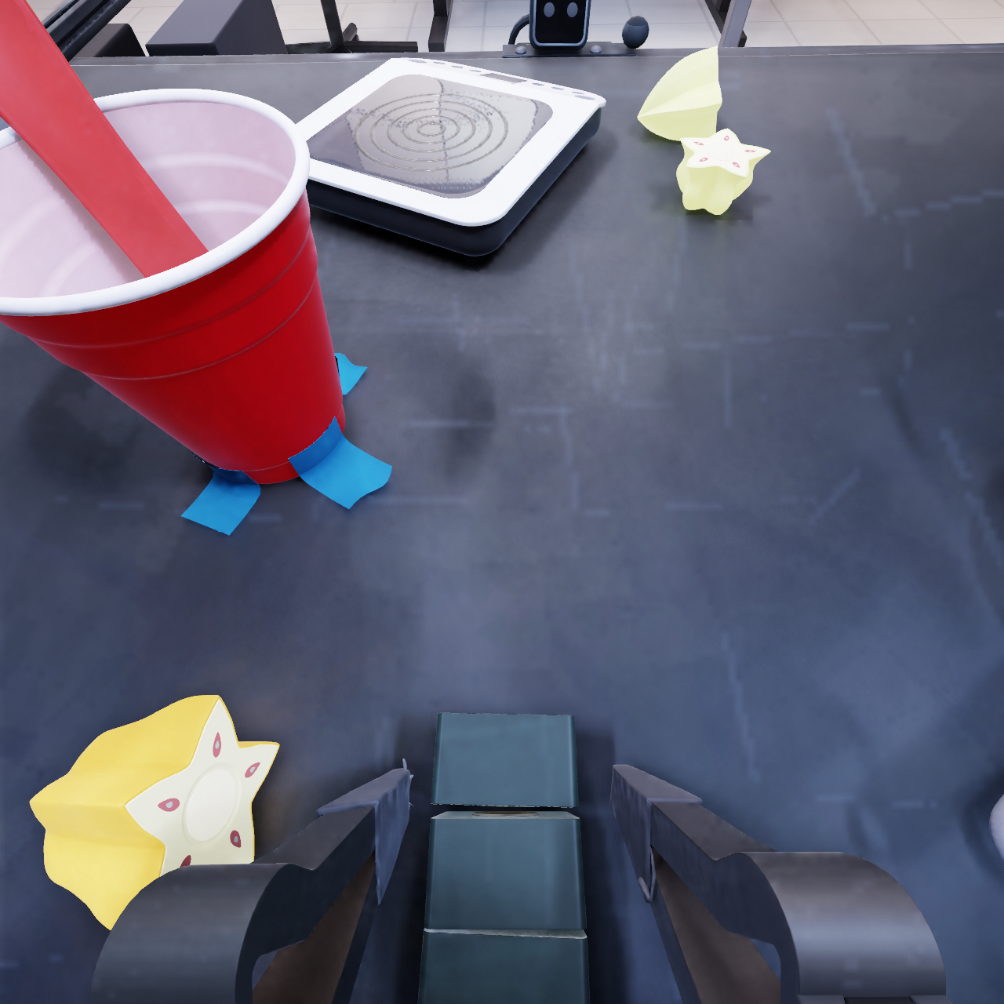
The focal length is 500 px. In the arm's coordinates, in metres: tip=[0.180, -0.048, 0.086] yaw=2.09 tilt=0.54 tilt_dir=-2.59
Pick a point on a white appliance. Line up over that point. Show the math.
White appliance: pixel (426, 150)
Where the gripper would land: (510, 789)
Gap right in the image ≈ -0.045 m
Gap up in the image ≈ 0.311 m
Image right, in the arm's axes = (cos(yaw), sin(yaw)) = (cos(2.09), sin(2.09)) = (-0.496, 0.868)
Image up, in the arm's axes = (-sin(yaw), cos(yaw)) = (-0.868, -0.496)
Move = gap right × image right + gap up × image up = -0.045 × (-0.496, 0.868) + 0.311 × (-0.868, -0.496) = (-0.248, -0.193) m
Target = tip + move = (0.180, -0.048) + (-0.248, -0.193) = (-0.068, -0.241) m
Length of the move = √((-0.248)² + (-0.193)²) = 0.314 m
Lined up already (within 0.02 m)? 0.314 ≥ 0.02, so no
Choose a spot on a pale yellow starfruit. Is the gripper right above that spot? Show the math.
Pale yellow starfruit: pixel (671, 100)
Where the gripper would land: (510, 789)
Gap right in the image ≈ 0.108 m
Gap up in the image ≈ 0.391 m
Image right, in the arm's axes = (cos(yaw), sin(yaw)) = (cos(2.09), sin(2.09)) = (-0.496, 0.868)
Image up, in the arm's axes = (-sin(yaw), cos(yaw)) = (-0.868, -0.496)
Move = gap right × image right + gap up × image up = 0.108 × (-0.496, 0.868) + 0.391 × (-0.868, -0.496) = (-0.393, -0.100) m
Target = tip + move = (0.180, -0.048) + (-0.393, -0.100) = (-0.213, -0.148) m
Length of the move = √((-0.393)² + (-0.100)²) = 0.406 m
Lined up (within 0.02 m)? 0.406 ≥ 0.02, so no
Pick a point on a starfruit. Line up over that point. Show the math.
Starfruit: pixel (719, 182)
Where the gripper would land: (510, 789)
Gap right in the image ≈ 0.120 m
Gap up in the image ≈ 0.297 m
Image right, in the arm's axes = (cos(yaw), sin(yaw)) = (cos(2.09), sin(2.09)) = (-0.496, 0.868)
Image up, in the arm's axes = (-sin(yaw), cos(yaw)) = (-0.868, -0.496)
Move = gap right × image right + gap up × image up = 0.120 × (-0.496, 0.868) + 0.297 × (-0.868, -0.496) = (-0.317, -0.043) m
Target = tip + move = (0.180, -0.048) + (-0.317, -0.043) = (-0.137, -0.091) m
Length of the move = √((-0.317)² + (-0.043)²) = 0.320 m
Lined up already (within 0.02 m)? 0.320 ≥ 0.02, so no
